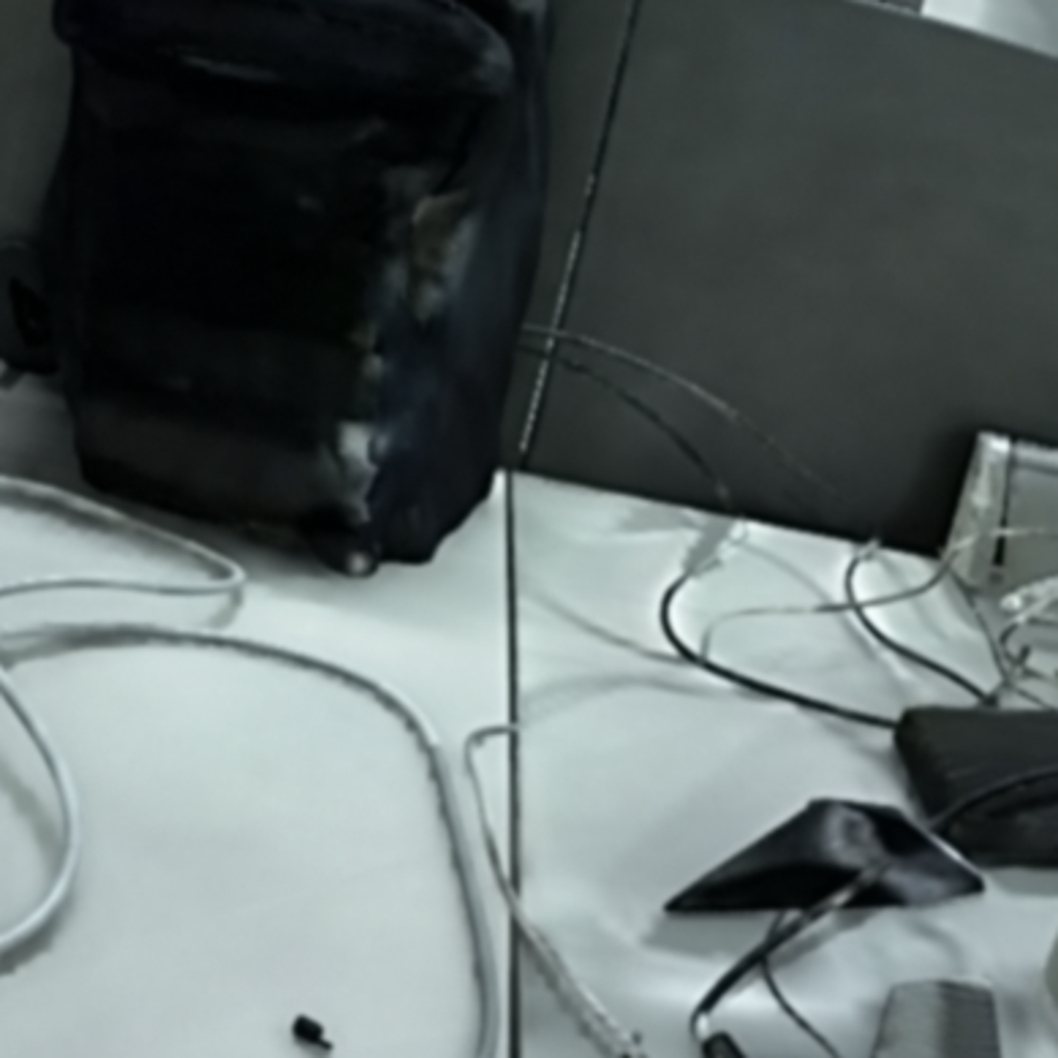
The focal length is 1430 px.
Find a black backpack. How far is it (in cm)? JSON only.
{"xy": [322, 20], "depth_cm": 76.7}
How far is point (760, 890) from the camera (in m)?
0.610
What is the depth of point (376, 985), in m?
0.535
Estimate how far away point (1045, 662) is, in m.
0.901
